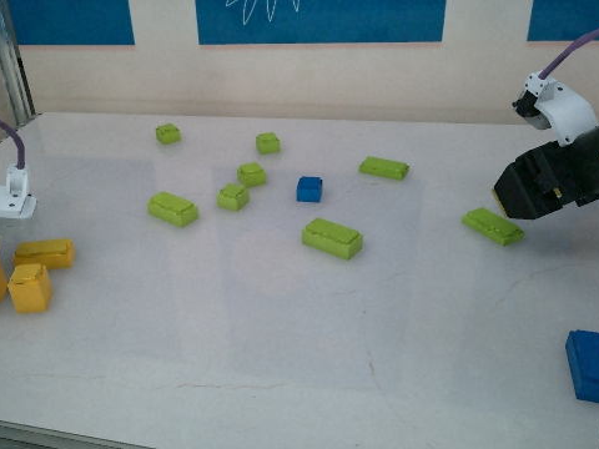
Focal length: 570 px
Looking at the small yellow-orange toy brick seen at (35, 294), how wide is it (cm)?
4.3
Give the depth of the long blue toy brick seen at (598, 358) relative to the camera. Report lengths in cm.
47.6
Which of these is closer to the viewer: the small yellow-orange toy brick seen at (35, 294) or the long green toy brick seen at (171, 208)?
small yellow-orange toy brick
